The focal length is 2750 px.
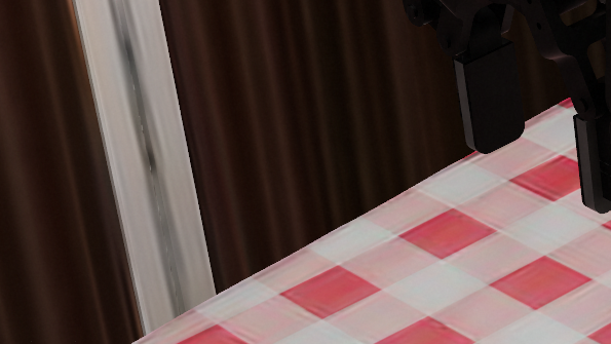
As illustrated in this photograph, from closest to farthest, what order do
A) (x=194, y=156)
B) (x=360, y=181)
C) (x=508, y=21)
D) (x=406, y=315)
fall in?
(x=508, y=21), (x=406, y=315), (x=194, y=156), (x=360, y=181)

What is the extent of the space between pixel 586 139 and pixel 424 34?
40.22 inches

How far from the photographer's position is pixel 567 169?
1.56 m

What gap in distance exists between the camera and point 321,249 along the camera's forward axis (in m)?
1.52

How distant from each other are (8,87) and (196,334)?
308mm

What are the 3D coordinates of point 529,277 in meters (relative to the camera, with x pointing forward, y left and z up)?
(1.458, -0.119, -0.056)

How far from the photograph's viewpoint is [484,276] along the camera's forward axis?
1.47 metres

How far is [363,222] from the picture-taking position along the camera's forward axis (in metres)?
1.54

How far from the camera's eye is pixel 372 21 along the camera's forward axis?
189.0cm

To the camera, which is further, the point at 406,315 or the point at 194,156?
the point at 194,156

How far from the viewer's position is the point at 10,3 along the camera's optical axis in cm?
168.1

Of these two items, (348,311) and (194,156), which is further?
(194,156)

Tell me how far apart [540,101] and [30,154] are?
1.555 feet

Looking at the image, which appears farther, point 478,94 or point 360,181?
point 360,181

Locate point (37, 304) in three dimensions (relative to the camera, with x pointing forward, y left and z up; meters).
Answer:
(1.766, 0.172, -0.085)

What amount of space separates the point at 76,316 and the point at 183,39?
0.632 ft

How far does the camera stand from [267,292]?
4.874 ft

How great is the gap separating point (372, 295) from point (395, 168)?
482 mm

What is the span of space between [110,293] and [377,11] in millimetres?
277

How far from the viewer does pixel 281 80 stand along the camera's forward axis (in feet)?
6.03

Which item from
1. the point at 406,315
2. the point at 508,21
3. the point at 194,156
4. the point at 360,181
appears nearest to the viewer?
the point at 508,21

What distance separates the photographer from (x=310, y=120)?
1.87m

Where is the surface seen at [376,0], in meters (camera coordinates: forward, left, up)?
(1.886, -0.049, 0.118)
